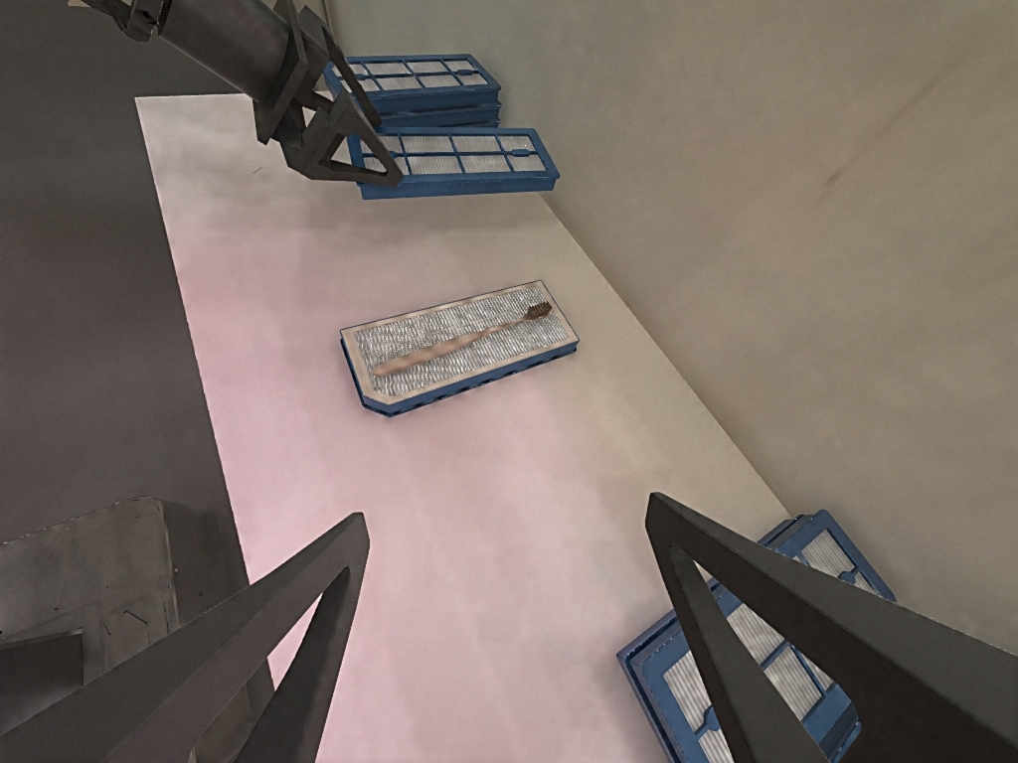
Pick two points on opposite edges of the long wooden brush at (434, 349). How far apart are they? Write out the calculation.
Real size ≈ 17.3 cm
Opposite edges: (371, 373), (551, 306)
Size in the image = √((551 − 371)² + (373 − 306)²) = 192 px
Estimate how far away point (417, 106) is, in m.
0.418
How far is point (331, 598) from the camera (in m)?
0.091
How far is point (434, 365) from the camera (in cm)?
29.3
